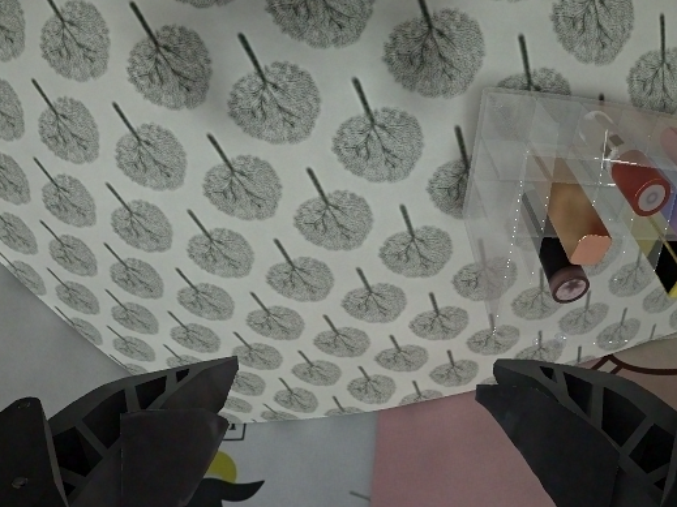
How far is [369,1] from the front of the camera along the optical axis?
0.556 feet

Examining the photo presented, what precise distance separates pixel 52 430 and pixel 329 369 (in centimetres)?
35.0

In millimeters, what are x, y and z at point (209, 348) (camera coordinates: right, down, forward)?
(-126, 93, 385)

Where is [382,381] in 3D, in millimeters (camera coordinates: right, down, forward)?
(46, 132, 413)

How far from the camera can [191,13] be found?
0.569 feet

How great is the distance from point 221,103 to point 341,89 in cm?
6.5

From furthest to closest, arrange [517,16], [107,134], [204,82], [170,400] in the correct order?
[107,134] > [204,82] > [517,16] > [170,400]

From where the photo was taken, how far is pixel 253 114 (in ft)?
0.703

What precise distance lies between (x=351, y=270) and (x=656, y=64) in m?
0.245

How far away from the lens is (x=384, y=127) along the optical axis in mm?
218

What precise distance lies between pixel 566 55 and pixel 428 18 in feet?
0.251

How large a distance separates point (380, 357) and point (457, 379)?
92 millimetres

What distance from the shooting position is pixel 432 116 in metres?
0.211

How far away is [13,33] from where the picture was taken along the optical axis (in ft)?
0.553

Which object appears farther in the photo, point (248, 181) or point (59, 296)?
point (59, 296)

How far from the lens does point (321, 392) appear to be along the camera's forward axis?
43.0 cm

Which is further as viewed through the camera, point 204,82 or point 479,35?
point 204,82

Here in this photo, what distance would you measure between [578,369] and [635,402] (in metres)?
0.024

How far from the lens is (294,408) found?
454mm

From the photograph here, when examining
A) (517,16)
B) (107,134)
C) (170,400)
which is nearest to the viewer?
(170,400)

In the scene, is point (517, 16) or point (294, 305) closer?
point (517, 16)

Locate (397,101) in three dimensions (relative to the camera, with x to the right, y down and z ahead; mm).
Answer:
(31, -80, 206)

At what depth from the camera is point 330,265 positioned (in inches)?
11.60
